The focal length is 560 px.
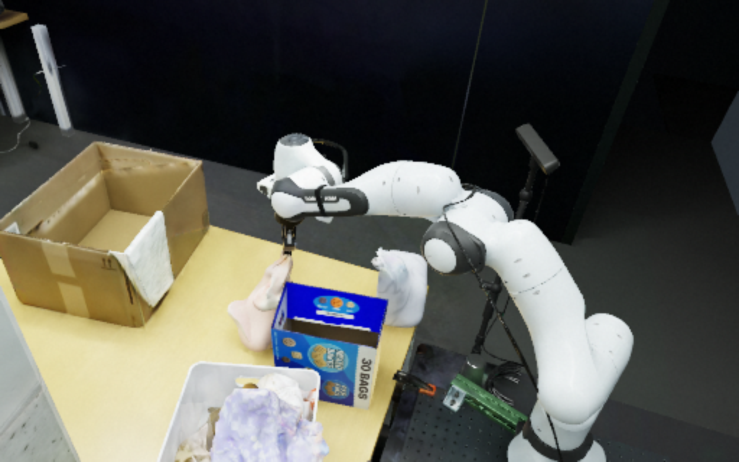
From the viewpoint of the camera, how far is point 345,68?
2.927 m

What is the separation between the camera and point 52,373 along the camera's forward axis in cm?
139.0

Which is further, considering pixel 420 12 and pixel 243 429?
pixel 420 12

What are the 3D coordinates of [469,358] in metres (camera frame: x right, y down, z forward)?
(0.254, 0.323, 1.416)

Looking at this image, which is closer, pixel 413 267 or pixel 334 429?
pixel 334 429

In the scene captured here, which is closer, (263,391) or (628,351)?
(628,351)

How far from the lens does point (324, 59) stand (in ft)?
9.620

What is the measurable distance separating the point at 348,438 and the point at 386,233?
1.872 meters

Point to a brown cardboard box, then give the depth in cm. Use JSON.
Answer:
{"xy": [107, 210], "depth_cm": 188.7}

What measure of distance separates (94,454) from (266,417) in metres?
0.442

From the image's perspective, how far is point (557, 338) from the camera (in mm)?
970

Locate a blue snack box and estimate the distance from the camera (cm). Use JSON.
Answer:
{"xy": [348, 352], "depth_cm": 126.7}

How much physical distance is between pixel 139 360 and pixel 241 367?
356mm

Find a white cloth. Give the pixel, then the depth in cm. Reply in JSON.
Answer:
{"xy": [159, 272], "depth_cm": 153.2}

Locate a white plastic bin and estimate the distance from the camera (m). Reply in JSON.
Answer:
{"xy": [220, 378], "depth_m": 1.284}

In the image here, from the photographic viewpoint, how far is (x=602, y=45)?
2523 millimetres

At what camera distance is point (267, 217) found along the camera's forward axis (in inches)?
123.85

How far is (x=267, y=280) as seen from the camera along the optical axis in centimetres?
147.3

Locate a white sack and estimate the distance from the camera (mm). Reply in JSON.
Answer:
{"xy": [396, 276], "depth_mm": 1488}

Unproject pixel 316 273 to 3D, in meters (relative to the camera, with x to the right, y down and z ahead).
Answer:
(-0.165, 0.133, 1.751)

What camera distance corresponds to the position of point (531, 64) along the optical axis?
2.656m

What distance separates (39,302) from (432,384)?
3.548ft
